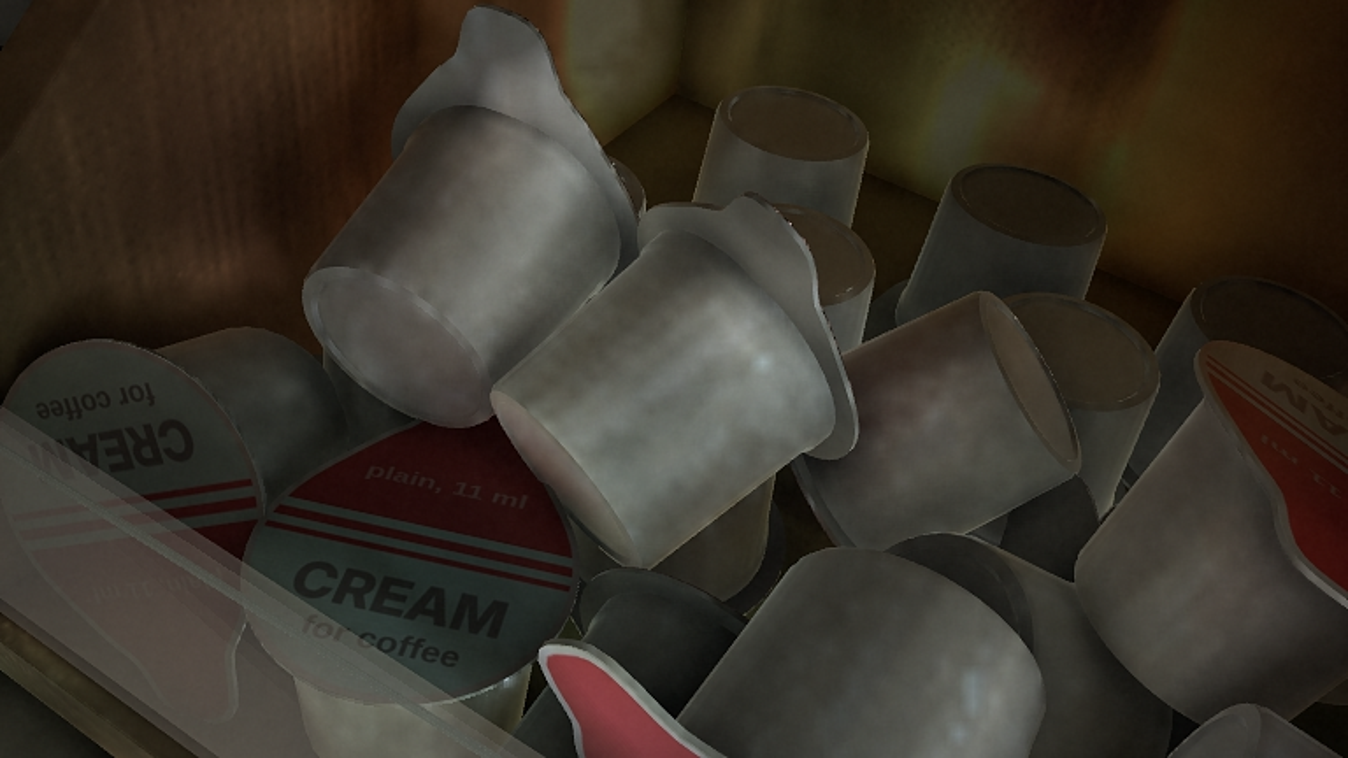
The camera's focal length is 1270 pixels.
Side to side, the width of the cream cup at (x=678, y=379) is about 1.0 inches.
The camera's distance to the cream cup at (x=678, y=379) comes out to 4.9 inches.
